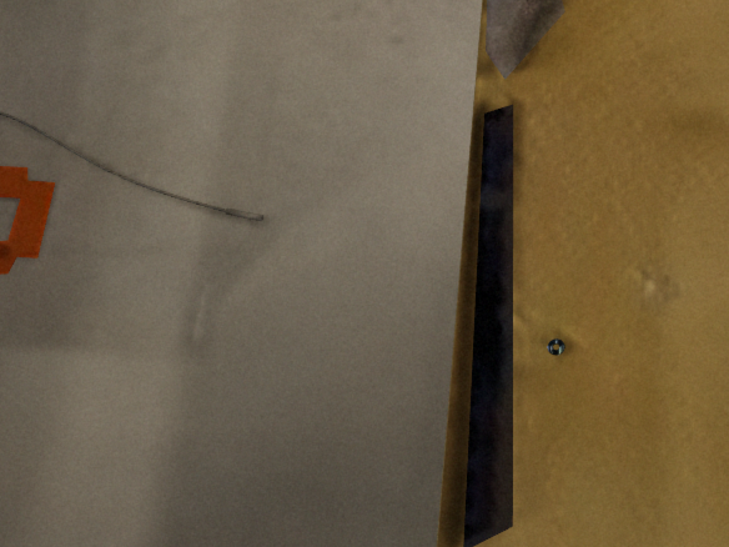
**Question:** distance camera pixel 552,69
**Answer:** 0.48 meters

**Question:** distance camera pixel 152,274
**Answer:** 1.63 meters

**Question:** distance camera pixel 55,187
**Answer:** 1.72 meters

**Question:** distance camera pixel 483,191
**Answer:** 0.47 meters

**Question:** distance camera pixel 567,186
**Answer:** 0.46 meters

